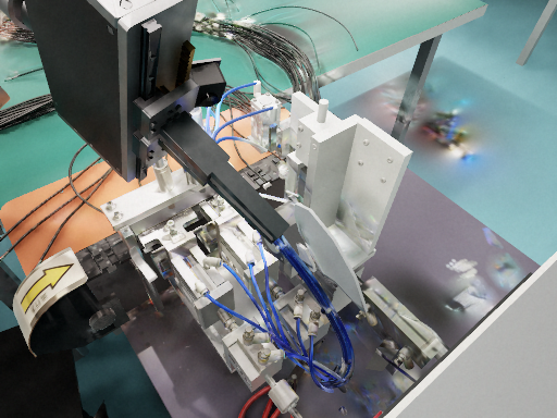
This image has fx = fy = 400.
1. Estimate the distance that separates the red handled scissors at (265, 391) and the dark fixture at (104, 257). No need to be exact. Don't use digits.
eleven inches
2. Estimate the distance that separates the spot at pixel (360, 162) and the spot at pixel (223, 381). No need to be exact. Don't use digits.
fourteen inches
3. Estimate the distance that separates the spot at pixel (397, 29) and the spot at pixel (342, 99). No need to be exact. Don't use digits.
thirty-five inches
